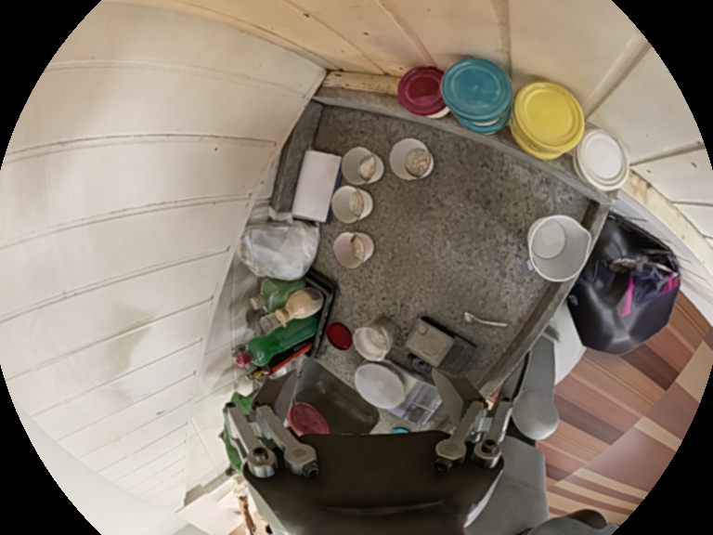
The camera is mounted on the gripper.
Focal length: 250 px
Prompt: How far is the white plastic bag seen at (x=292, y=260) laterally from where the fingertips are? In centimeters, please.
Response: left by 15.5 cm

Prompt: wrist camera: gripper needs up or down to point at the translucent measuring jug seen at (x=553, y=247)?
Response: up

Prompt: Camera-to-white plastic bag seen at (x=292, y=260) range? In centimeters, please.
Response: 57.9 cm

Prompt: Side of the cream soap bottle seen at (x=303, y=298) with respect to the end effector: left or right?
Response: left

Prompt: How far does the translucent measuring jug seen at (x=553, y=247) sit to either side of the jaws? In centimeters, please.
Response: right by 33.1 cm

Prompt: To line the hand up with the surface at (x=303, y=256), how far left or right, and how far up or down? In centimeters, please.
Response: left by 13.2 cm, up by 8.0 cm

